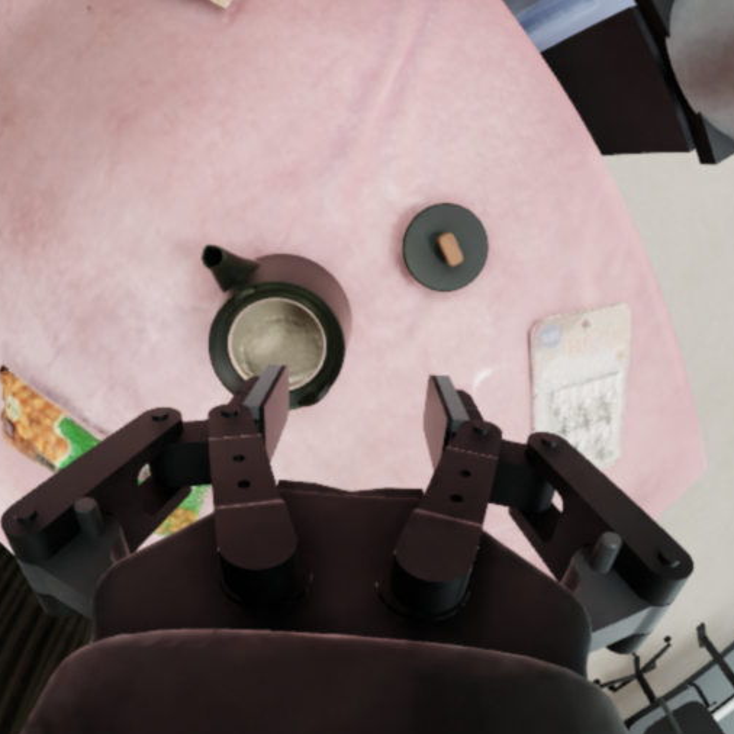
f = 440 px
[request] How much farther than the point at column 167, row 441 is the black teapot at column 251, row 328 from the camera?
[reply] The gap is 0.194 metres.
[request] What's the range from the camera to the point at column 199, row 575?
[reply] Estimated at 0.062 metres.
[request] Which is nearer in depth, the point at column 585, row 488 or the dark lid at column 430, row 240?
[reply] The point at column 585, row 488 sits closer.
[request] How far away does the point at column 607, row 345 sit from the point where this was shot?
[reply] I'd say 0.337 metres.
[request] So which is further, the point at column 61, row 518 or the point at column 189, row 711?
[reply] The more distant is the point at column 61, row 518.
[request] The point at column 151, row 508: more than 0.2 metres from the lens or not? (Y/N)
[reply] N
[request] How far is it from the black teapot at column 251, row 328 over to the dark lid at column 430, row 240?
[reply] About 0.136 metres apart.
